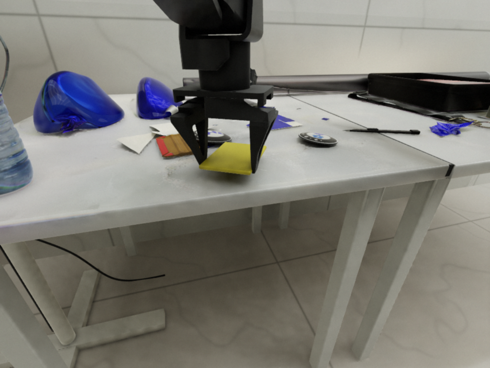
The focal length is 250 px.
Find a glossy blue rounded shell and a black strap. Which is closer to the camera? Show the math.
Glossy blue rounded shell: at (59, 107), depth ≈ 47.1 cm
Black strap: at (380, 101), depth ≈ 78.2 cm
Compare the depths: 47.1 < 78.2
Closer: glossy blue rounded shell
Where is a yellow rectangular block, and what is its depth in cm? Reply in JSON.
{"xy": [240, 155], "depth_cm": 35.2}
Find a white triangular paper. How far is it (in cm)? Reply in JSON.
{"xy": [134, 144], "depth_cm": 44.6}
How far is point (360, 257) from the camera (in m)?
0.532
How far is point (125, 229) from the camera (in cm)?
109.9
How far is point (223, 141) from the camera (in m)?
0.448
